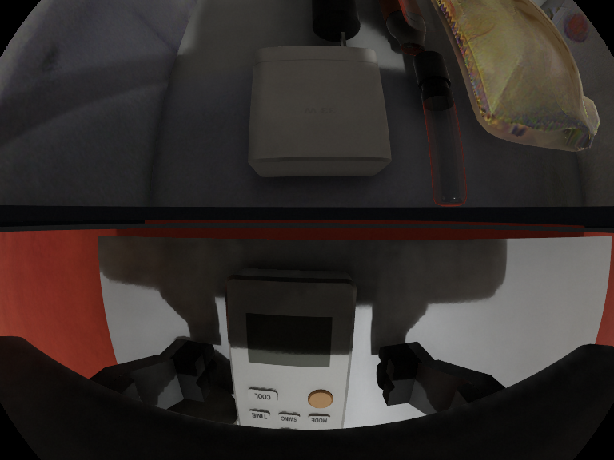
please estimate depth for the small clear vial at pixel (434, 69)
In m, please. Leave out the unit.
0.093
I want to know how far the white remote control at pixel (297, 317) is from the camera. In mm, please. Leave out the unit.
74
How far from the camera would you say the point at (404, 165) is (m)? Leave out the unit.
0.115
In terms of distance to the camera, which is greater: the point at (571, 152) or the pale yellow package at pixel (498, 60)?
point at (571, 152)
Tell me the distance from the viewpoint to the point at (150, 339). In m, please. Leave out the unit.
0.094
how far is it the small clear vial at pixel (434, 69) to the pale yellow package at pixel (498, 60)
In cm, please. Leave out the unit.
3.7
